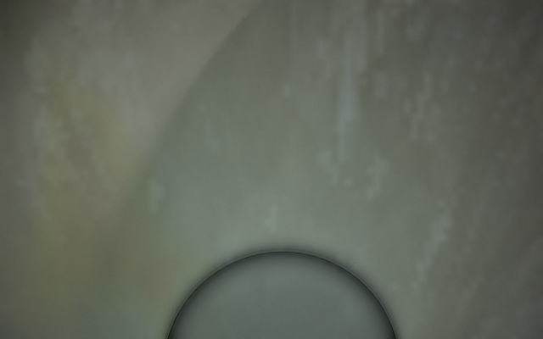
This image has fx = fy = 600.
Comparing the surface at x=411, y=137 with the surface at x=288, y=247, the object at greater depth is the surface at x=288, y=247.
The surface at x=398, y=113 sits 0.116 m from the camera.
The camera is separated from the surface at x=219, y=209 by 0.145 m.
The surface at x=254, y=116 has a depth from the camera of 0.126 m.
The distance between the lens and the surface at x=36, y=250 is 0.088 m.
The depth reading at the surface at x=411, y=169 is 0.122 m.
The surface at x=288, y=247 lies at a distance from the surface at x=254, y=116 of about 0.051 m.
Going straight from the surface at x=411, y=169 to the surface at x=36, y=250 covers 0.073 m.
